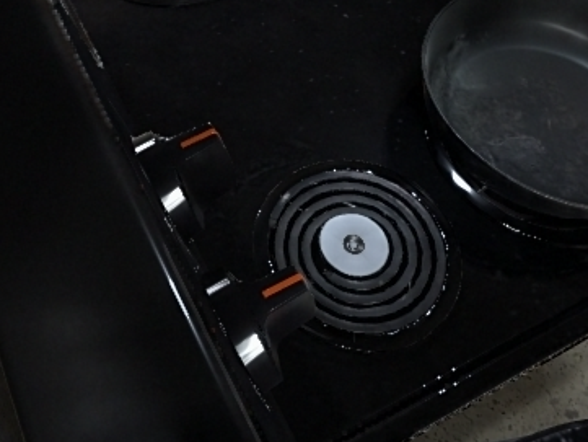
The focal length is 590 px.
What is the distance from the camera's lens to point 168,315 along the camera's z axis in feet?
0.57

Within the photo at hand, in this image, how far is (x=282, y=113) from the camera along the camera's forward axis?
22.81 inches

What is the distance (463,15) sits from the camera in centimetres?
60.3

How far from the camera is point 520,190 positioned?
499mm

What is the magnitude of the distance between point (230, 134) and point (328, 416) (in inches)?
10.47

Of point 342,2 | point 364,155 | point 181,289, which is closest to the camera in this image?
point 181,289

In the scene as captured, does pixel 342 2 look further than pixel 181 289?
Yes

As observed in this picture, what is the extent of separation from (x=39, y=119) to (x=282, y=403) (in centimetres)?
31.6

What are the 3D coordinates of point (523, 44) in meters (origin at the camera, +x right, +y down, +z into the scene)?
(0.236, -0.186, 0.640)

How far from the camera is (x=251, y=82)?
1.944 feet

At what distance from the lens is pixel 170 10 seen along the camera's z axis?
62.5cm

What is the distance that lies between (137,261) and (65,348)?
33 mm

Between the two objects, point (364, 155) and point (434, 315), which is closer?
point (434, 315)

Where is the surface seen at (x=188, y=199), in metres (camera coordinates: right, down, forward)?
(-0.046, -0.010, 0.249)

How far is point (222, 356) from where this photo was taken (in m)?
0.17

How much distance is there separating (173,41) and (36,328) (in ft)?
1.61

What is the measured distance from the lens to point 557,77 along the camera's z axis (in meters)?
0.62

